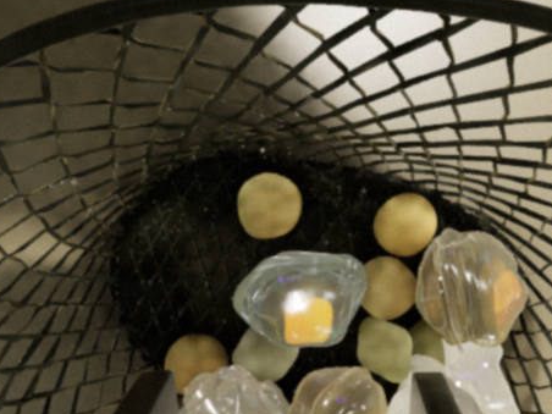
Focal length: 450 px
Checking: how far is the tan disc at (x=386, y=276) from my camera right now?
1) 25.8 cm
2) 16.4 cm
Answer:
2)
Looking at this photo, what's the depth of the clear wrapper at (x=233, y=399)?
1) 33.1 cm
2) 16.6 cm
Answer:
2)
I'd like the distance from the camera to the clear plastic package at (x=358, y=404).
1) 3.8 cm
2) 30.2 cm
3) 7.5 cm
4) 15.1 cm
Answer:
4)
The spot at pixel (x=424, y=408) closer than the packet at (x=299, y=296)?
1) Yes
2) No
Answer:
1)
I'd like the distance from the camera to the yellow-tan disc at (x=259, y=203).
1) 34.7 cm
2) 149.9 cm
3) 16.7 cm
4) 72.1 cm
Answer:
3)
